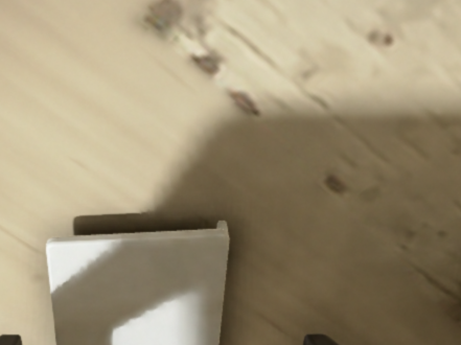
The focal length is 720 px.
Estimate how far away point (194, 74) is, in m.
0.09
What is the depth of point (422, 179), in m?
0.10
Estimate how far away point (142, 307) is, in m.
0.10
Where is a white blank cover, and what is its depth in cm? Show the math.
Location: (106, 299)
Opposite edges: (55, 339), (220, 323)
Apparent span = √((220 - 55)² + (339 - 323)²) = 166 px
Real span ≈ 2.5 cm
Distance from the camera = focal length × real span / apparent span = 720 × 2.5 / 166 = 10.8 cm
